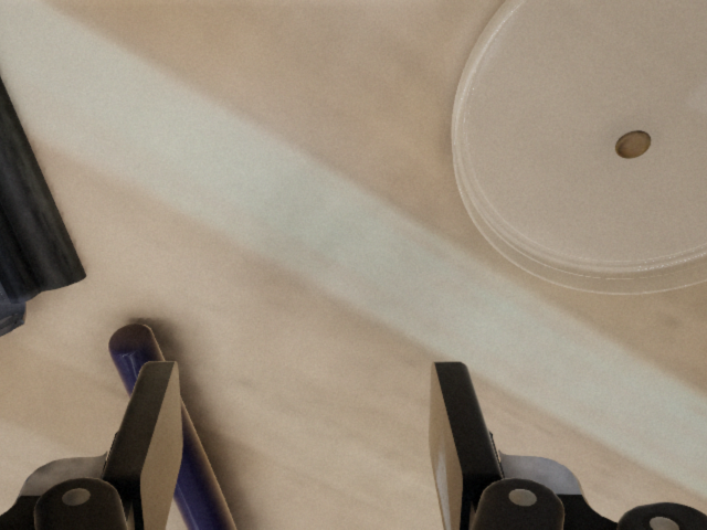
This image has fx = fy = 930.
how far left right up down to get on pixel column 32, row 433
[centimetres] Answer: Adjust 6.9 centimetres left and 3.5 centimetres down.
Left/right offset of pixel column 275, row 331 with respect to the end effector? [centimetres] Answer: Should be 0.7 centimetres left.
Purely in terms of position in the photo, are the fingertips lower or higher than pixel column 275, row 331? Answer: The fingertips are lower in the photo.
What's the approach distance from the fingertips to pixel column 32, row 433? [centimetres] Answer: 4.0 centimetres forward.
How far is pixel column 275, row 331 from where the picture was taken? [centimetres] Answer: The depth is 21.0 centimetres.
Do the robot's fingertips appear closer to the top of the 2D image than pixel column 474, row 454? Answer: Yes.
